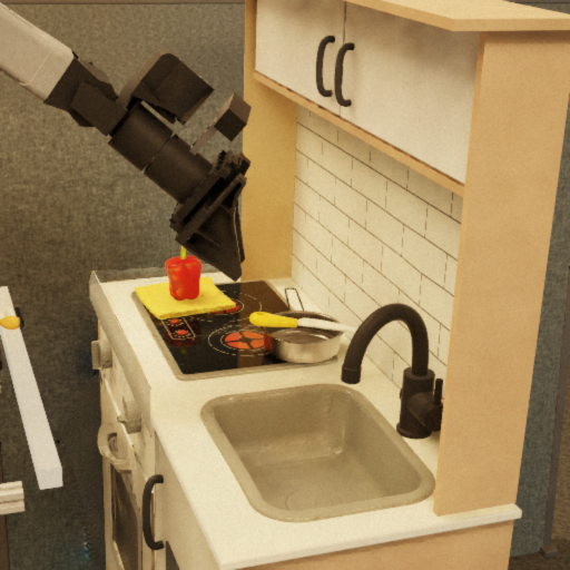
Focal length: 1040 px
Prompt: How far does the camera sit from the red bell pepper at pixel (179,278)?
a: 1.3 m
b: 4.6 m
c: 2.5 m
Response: a

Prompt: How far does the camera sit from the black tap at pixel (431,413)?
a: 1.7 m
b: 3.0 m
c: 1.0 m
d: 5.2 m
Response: c

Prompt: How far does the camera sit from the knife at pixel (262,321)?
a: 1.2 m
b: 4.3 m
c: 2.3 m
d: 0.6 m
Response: a

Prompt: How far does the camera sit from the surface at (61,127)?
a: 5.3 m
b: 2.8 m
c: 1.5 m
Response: c

